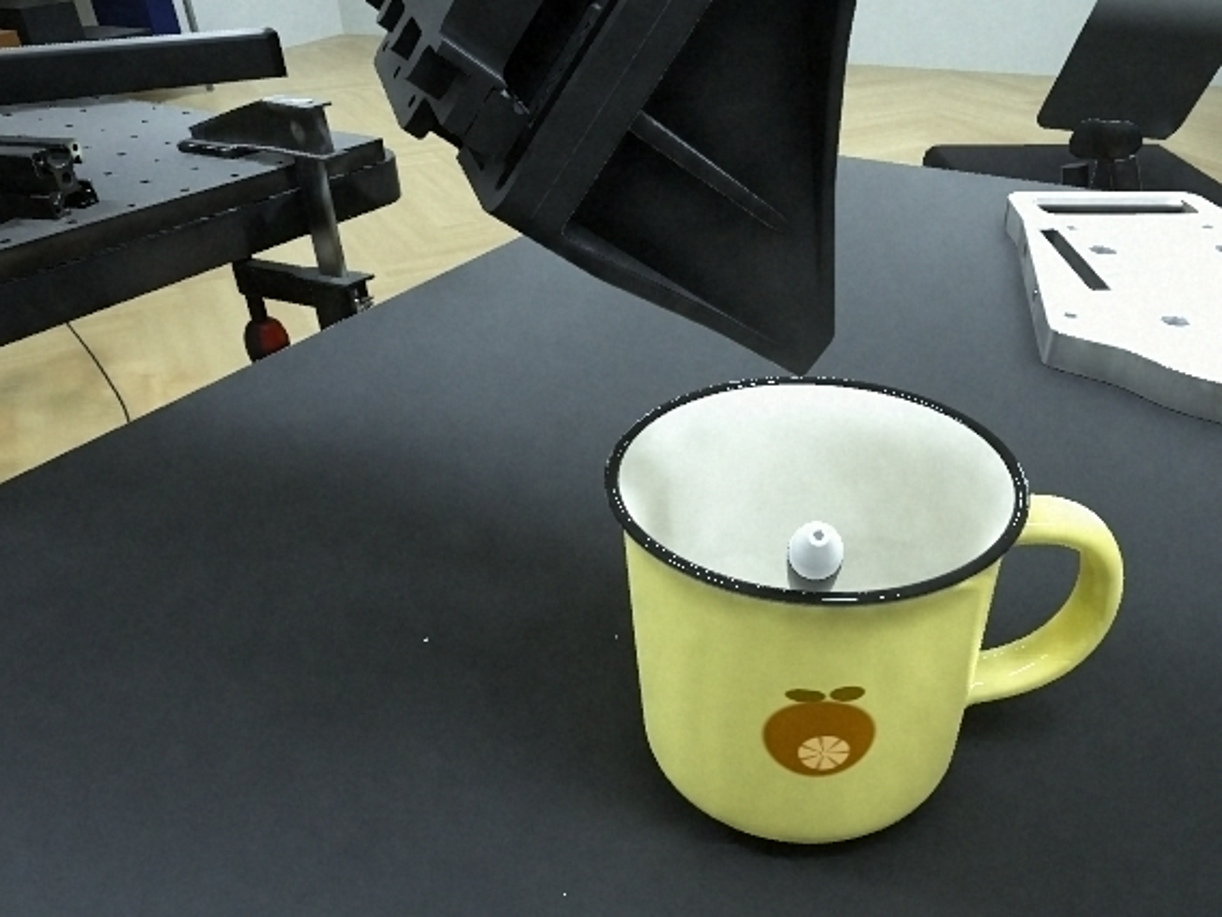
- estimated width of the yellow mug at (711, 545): 0.117 meters
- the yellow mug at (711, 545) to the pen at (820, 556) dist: 0.111 meters
